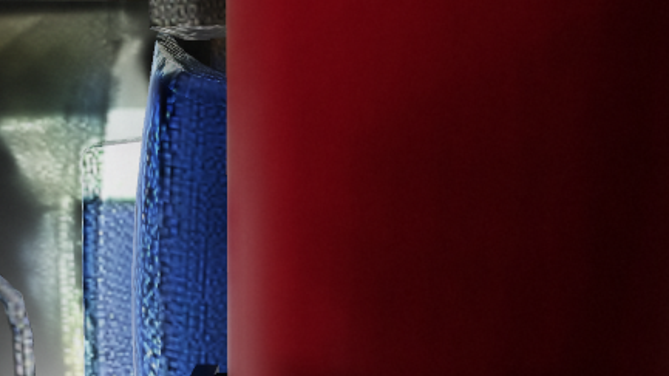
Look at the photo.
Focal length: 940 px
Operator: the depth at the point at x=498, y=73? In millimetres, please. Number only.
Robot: 105
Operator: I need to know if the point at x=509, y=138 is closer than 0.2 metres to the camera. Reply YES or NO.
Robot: YES.
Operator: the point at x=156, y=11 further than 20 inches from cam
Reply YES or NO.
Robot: NO.
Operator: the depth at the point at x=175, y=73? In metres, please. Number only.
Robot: 0.168
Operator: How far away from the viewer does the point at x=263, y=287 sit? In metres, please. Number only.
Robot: 0.123
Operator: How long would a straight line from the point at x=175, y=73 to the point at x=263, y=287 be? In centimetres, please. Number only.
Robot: 5.9
